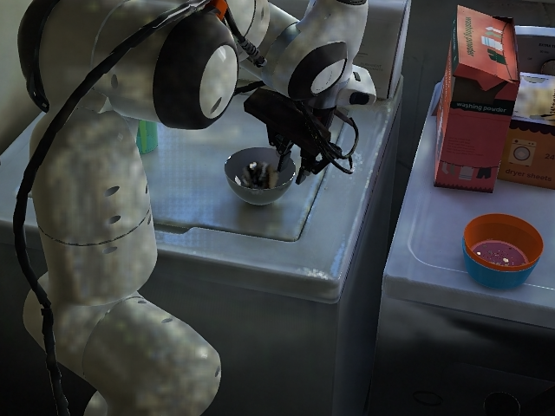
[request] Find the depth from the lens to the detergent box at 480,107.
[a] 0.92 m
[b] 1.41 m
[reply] b
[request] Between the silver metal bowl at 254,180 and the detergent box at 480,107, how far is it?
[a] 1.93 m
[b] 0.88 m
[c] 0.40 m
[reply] c
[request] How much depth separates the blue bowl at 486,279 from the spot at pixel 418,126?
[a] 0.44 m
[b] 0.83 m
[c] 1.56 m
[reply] b
